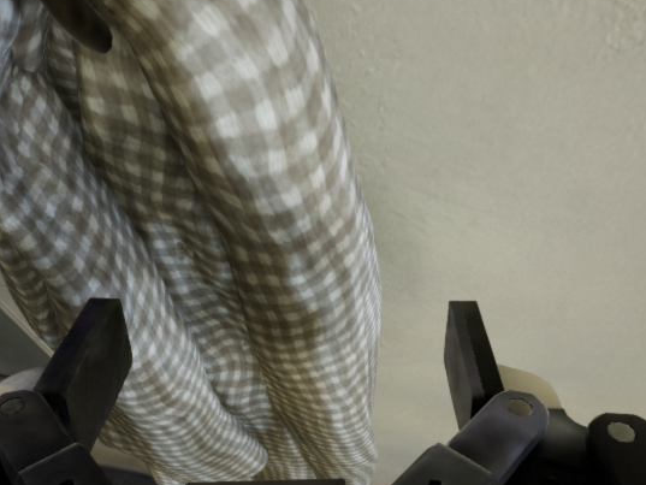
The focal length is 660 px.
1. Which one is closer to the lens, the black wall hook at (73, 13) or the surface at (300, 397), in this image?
the black wall hook at (73, 13)
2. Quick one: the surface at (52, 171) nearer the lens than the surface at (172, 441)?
yep
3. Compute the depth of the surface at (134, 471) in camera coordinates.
1253 mm
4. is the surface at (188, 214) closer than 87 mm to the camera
nope
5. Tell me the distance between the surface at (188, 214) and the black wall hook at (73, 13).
73 mm
